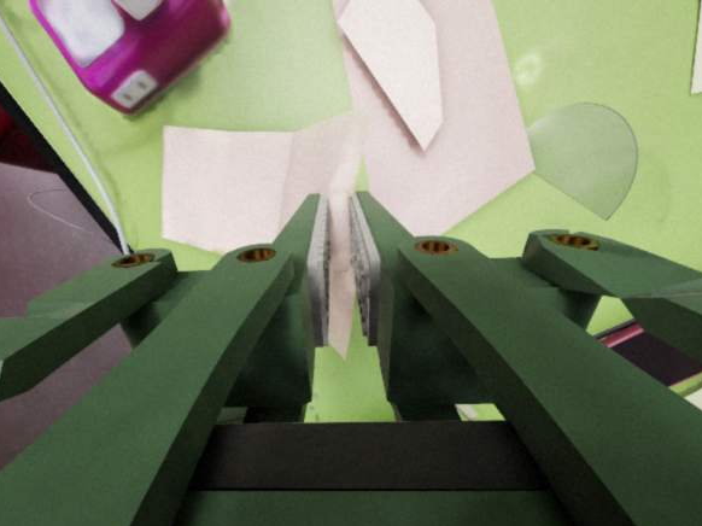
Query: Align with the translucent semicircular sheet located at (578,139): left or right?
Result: Right.
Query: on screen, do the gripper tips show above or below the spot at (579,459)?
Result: Above.
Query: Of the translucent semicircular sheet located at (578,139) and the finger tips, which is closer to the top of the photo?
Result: The translucent semicircular sheet located at (578,139).
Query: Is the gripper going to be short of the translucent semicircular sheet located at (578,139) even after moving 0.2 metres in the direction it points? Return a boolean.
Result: False
